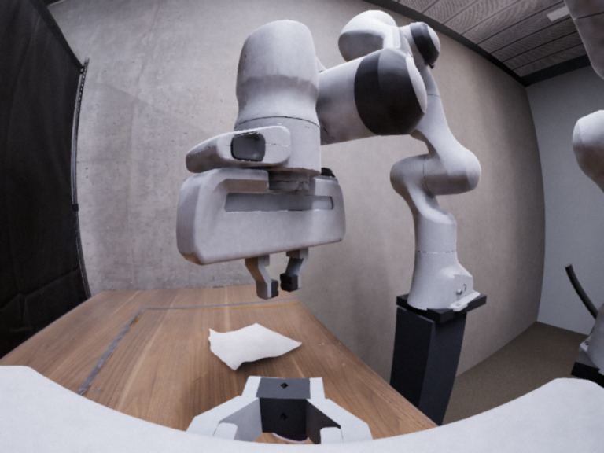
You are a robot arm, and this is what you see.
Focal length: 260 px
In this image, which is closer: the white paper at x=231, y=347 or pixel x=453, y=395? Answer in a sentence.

The white paper at x=231, y=347 is closest.

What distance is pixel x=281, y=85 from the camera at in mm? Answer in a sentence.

The camera is 211 millimetres from pixel x=281, y=85.

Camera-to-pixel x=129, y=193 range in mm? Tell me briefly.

Estimated at 825 millimetres.

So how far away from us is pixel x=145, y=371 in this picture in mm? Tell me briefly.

Close to 341 millimetres.

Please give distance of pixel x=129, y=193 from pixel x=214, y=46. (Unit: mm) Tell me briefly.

About 712 millimetres, straight-line.

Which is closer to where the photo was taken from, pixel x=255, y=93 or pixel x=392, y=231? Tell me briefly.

Pixel x=255, y=93, I think.

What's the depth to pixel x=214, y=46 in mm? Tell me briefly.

Somewhere near 899 millimetres.

